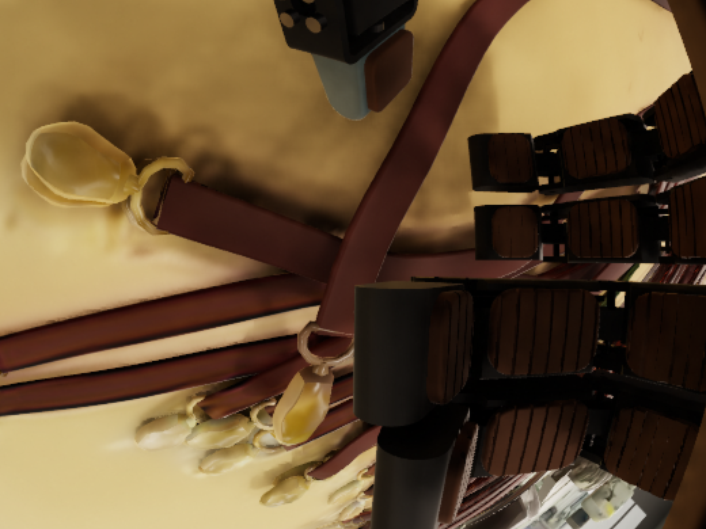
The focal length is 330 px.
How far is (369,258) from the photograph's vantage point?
0.10m

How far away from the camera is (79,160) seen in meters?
0.06

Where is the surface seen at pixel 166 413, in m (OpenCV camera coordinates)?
(-0.089, 0.069, 0.127)

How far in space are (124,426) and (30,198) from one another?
0.11 meters

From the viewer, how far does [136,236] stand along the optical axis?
94mm

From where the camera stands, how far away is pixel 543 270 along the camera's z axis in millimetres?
186

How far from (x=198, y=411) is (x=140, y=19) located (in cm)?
15.8

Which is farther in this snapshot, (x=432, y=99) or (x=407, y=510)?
(x=432, y=99)

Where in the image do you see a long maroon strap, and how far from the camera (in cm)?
(192,212), 8.5 cm

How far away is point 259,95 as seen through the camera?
0.297 ft

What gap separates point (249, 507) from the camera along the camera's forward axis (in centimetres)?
18.9

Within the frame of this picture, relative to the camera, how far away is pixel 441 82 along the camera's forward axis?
0.10 metres

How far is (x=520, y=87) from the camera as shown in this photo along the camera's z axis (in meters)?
0.12

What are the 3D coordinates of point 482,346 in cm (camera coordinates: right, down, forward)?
(2.6, 1.6, 6.2)

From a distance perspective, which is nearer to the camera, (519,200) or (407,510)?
(407,510)

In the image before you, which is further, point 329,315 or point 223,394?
point 223,394

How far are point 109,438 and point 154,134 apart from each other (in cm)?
14.8

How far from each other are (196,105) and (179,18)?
29 mm
